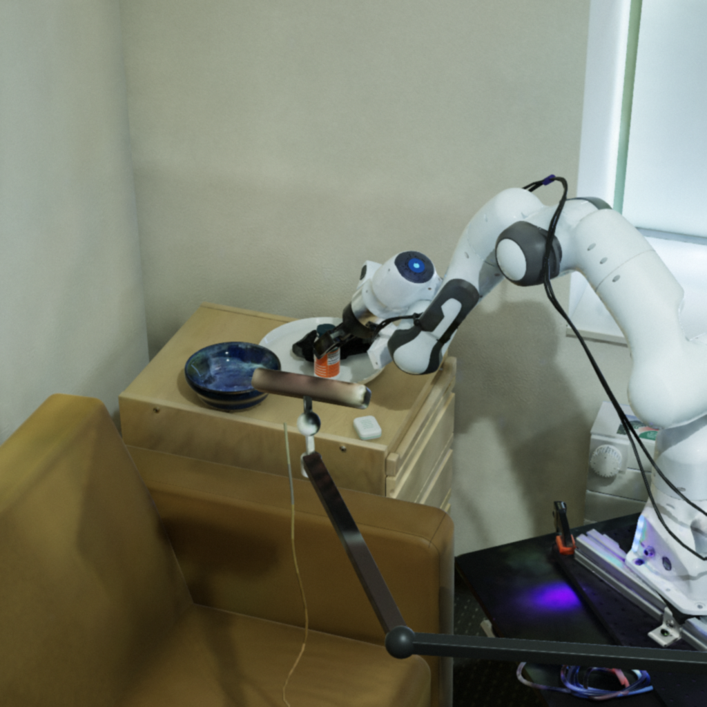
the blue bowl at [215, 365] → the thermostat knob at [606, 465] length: 0.79 metres
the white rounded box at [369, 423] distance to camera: 2.94 metres
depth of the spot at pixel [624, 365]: 3.21 metres
